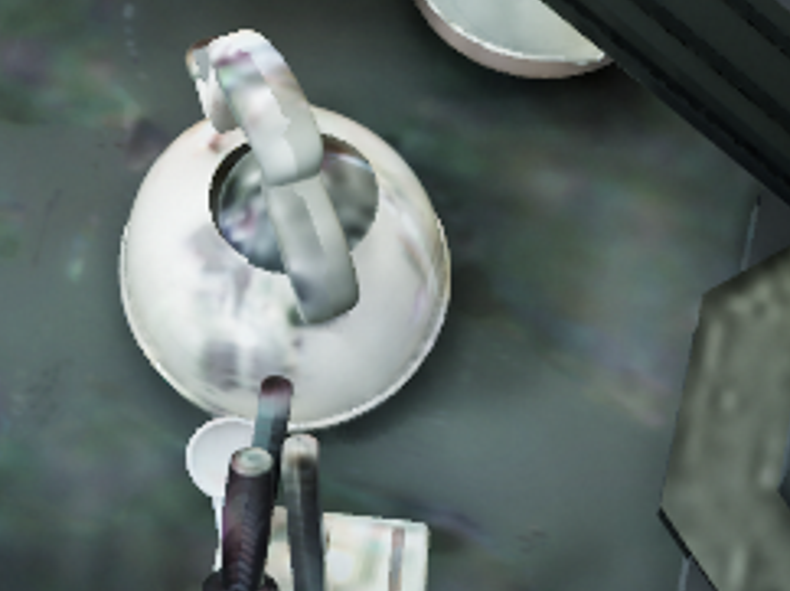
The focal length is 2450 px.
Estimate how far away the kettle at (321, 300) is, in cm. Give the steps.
Physical span ≈ 12.4 cm
Edges: (157, 160), (411, 378)
Span in pixels = √((411 - 157)² + (378 - 160)²) = 335 px
Depth = focal length × physical span / span in pixels = 2450 × 12.4 / 335 = 90.7 cm
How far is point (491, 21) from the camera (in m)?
1.00
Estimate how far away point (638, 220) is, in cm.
96.6
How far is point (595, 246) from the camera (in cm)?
96.0
